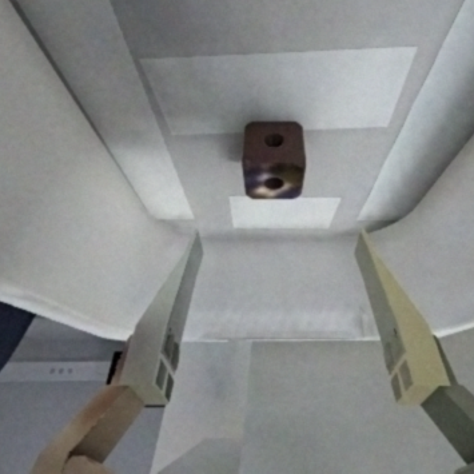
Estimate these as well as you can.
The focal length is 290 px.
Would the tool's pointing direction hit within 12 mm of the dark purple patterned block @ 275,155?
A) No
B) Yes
A

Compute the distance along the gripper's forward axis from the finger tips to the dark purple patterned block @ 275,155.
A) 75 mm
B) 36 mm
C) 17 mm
B

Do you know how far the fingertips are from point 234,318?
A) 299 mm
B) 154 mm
B

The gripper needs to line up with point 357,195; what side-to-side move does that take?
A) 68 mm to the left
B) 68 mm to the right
B

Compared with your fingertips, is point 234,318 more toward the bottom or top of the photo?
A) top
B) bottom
B

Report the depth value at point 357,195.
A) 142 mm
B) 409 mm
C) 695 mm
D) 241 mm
D

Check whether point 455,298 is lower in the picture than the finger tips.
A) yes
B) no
A

